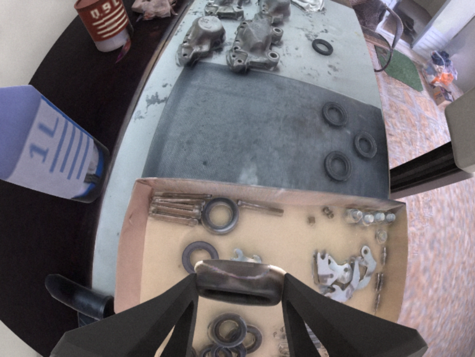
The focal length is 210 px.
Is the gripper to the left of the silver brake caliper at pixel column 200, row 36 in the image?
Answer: No
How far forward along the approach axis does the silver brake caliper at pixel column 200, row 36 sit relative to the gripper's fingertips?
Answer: 24.0 centimeters.
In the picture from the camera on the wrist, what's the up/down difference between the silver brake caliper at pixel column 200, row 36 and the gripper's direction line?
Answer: About 23.1 centimeters up.
